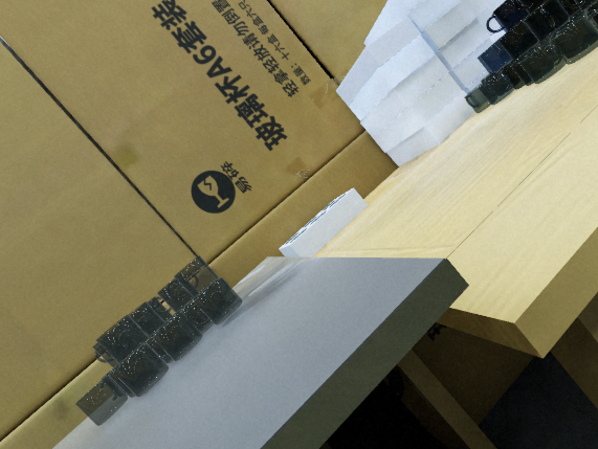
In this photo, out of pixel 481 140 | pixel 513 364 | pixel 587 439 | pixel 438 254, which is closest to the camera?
pixel 438 254

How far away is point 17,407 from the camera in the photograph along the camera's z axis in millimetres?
852

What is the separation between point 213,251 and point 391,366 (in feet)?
2.81

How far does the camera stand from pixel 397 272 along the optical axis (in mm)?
193

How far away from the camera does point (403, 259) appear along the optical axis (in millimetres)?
204

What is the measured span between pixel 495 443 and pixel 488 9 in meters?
1.17

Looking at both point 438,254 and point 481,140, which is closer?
point 438,254

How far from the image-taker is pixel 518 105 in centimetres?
60.4

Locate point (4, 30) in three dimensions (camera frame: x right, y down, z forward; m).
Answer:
(-0.728, -0.480, 0.929)

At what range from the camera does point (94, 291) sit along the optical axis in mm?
907

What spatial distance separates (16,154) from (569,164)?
1.10m

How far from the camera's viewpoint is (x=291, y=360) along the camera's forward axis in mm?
198

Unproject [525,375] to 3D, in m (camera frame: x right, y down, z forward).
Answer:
(0.697, 0.464, 1.089)

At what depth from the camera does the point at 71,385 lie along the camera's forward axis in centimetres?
85.7

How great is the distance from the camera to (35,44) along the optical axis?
3.080 ft

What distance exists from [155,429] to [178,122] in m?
0.85
